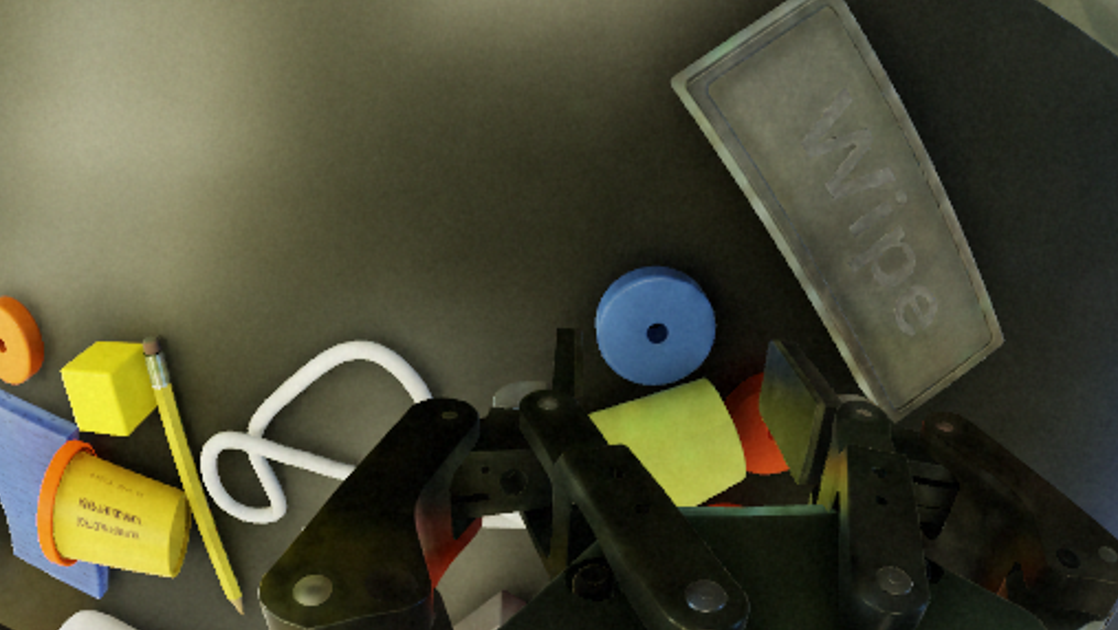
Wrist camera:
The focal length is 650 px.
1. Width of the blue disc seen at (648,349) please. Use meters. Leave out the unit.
0.036
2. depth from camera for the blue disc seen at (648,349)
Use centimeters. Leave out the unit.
19.4
